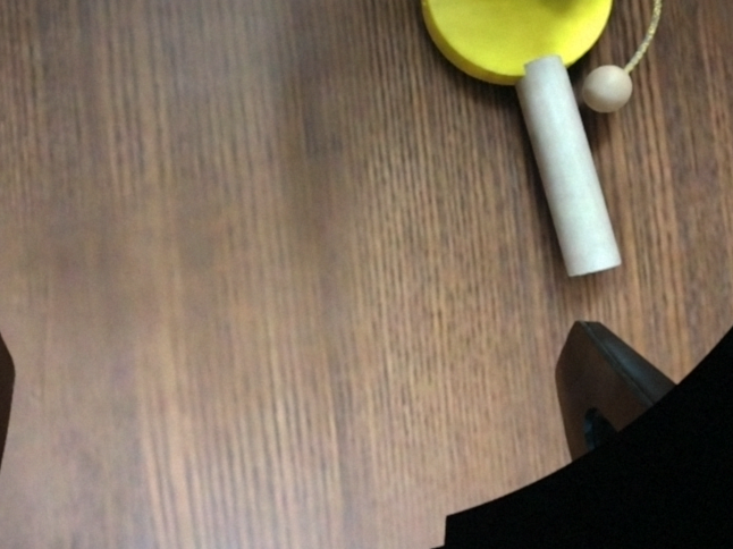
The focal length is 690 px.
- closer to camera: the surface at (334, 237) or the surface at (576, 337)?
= surface at (576, 337)
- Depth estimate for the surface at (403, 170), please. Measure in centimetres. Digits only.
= 19.0
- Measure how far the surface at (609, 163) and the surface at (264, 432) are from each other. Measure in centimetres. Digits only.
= 12.1
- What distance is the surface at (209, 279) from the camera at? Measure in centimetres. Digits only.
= 18.4
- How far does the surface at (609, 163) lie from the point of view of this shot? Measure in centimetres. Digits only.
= 19.6
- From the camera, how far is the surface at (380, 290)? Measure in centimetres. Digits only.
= 19.0
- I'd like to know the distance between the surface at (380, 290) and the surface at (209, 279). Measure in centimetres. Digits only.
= 4.7
